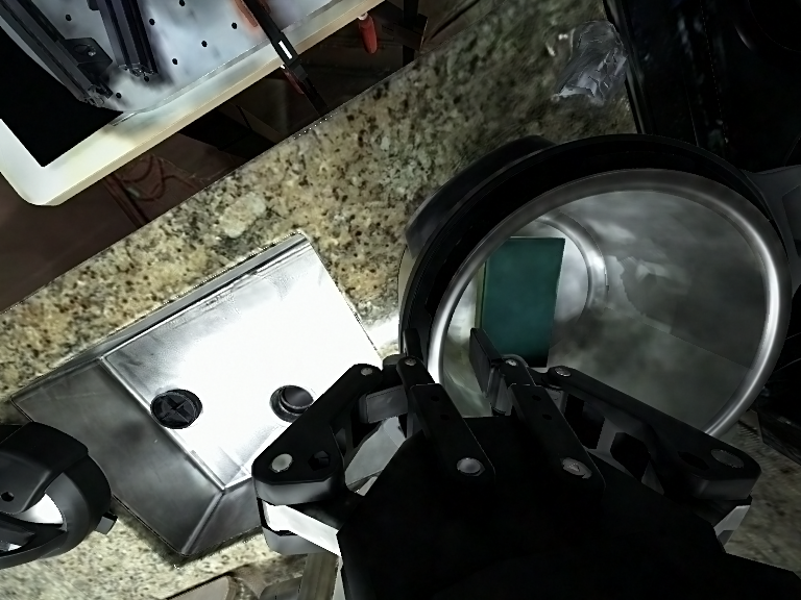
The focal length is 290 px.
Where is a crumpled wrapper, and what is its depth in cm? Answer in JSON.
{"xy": [590, 58], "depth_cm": 28.2}
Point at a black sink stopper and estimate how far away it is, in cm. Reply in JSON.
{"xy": [176, 401], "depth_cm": 56.9}
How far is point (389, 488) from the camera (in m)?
0.071
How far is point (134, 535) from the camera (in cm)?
47.9
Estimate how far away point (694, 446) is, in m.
0.083
